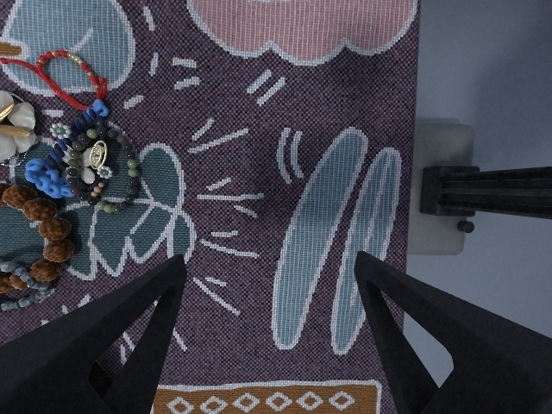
Along the camera's viewing axis, the red cord bracelet at (80, 62) is 19.4 centimeters out.
The distance from the camera to the grey blue bead bracelet at (32, 298) is 20.8 centimeters.
The distance between the lens and the blue twisted cord at (40, 176) is 18.8 centimeters.
The image puts pixel (147, 335) at a depth of 9.2 centimeters.
From where the picture was taken, the charm strand at (97, 162) is about 19.1 centimeters away.
Pixel (179, 61) sits 19.4 centimeters from the camera.
From the lens, pixel (174, 42) is about 19.4 centimeters away.
The vector from the blue twisted cord at (40, 176) to the charm strand at (97, 162) has a length of 4.6 centimeters.
